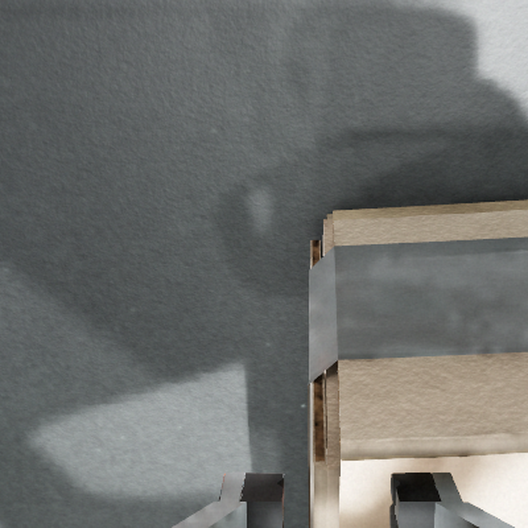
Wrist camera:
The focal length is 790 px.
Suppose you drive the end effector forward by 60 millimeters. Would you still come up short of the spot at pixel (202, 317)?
Yes
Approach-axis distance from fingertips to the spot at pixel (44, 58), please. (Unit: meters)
Roughly 0.046 meters
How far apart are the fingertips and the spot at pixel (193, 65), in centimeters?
Roughly 12.3 centimeters
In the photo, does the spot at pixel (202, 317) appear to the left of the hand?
Yes
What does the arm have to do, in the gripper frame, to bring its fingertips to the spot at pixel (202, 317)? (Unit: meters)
0.043 meters to the left, then 0.023 meters up, then 0.081 meters forward
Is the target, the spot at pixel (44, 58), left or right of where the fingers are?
Left
